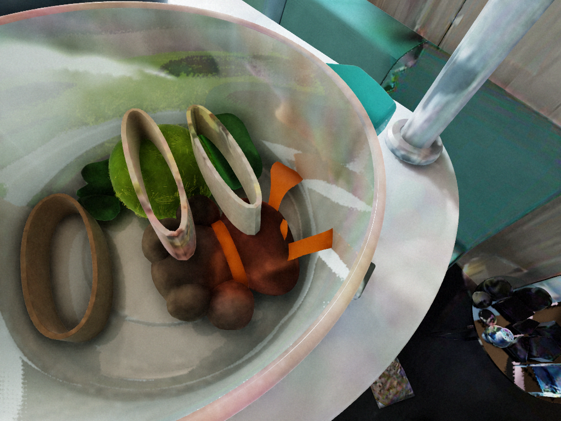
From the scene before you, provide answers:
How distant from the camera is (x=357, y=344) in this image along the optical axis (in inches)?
4.83

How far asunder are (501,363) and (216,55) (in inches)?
50.88

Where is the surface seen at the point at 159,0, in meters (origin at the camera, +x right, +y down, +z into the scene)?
(-0.062, -0.108, 0.134)

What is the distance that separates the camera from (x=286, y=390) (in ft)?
0.36

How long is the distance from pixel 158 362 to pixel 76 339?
2.6cm

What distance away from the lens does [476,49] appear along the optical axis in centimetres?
13.3

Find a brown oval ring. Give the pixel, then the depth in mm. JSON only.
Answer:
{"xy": [46, 209], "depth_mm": 99}

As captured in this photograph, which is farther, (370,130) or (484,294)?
(484,294)

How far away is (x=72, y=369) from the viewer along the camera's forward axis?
80 millimetres

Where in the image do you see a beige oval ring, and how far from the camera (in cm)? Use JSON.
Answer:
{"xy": [182, 238], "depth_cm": 6.4}

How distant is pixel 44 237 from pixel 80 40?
7.2cm

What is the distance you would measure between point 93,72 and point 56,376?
0.342 feet

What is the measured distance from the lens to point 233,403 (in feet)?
0.12

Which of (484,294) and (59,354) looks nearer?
(59,354)

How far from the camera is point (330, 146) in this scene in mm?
93

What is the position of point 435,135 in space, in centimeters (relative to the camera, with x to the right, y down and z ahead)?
(10.6, -5.1, 17.8)

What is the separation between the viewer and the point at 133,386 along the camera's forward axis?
0.263 ft

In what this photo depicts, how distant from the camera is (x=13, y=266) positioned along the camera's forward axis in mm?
92

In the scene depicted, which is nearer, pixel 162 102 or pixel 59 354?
pixel 59 354
